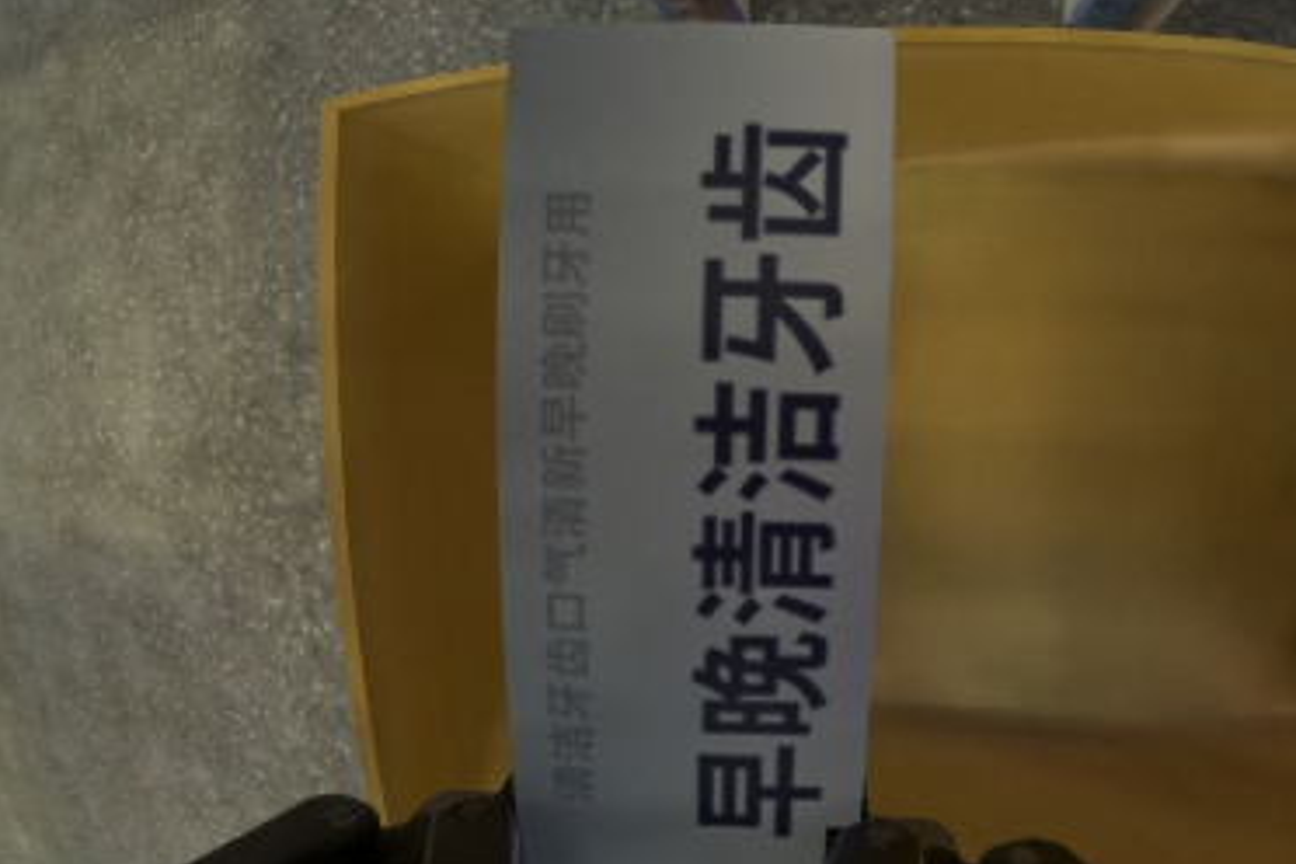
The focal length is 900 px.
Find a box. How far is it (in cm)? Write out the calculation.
Pixel: (670, 297)
Edges: (498, 501), (880, 510)
Span in the image = √((880 − 498)² + (510 − 501)²) = 382 px
Actual span ≈ 4.9 cm
Distance from the camera = focal length × actual span / span in the image = 900 × 4.9 / 382 = 11.5 cm
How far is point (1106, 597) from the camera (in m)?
0.468
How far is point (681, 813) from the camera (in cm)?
11.9
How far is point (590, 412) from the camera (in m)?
0.111
